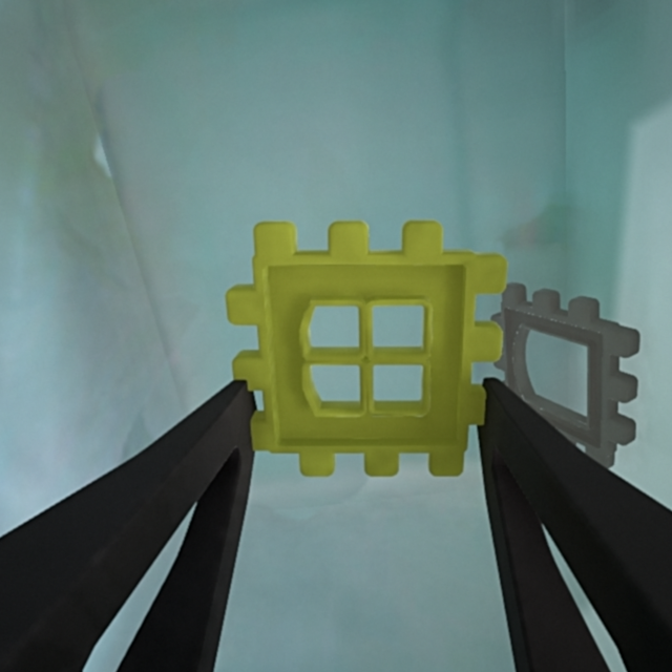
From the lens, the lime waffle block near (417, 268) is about 3.7 inches away.
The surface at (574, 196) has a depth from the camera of 6.0 inches.
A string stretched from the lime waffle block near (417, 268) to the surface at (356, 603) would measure 5.0 inches.
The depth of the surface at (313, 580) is 7.0 inches.
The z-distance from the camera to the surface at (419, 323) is 7.0 inches.
